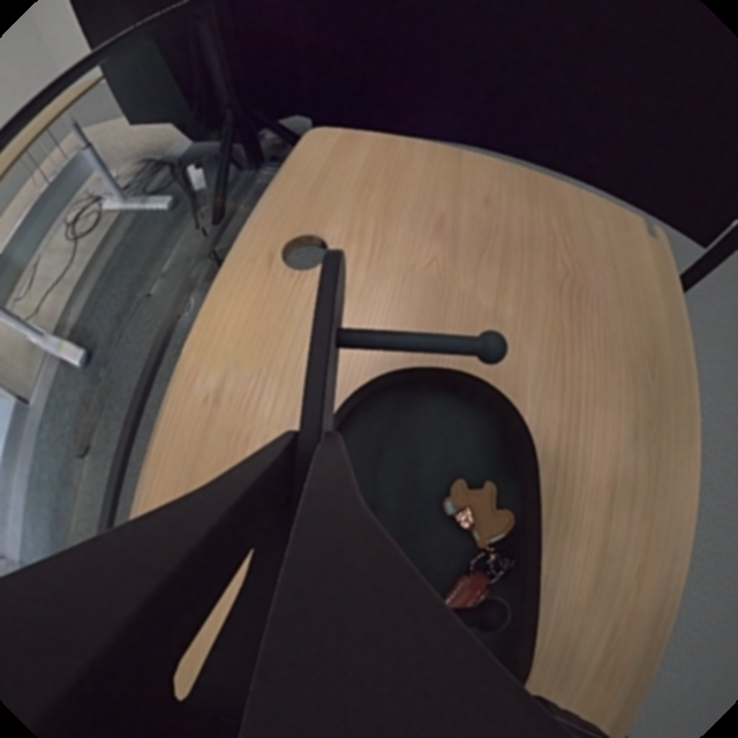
Question: Tell me how far into the scene the keychain located at (x=490, y=529) sits, measured from the camera. [centimeters]
Answer: roughly 21.9 cm

Question: Tell me how far into the scene the spot at (x=204, y=477) sits, measured from the camera. [centimeters]
Answer: roughly 26.3 cm

Question: Tell me how far into the scene the spot at (x=456, y=449) sits, measured from the camera. [centimeters]
Answer: roughly 24.7 cm

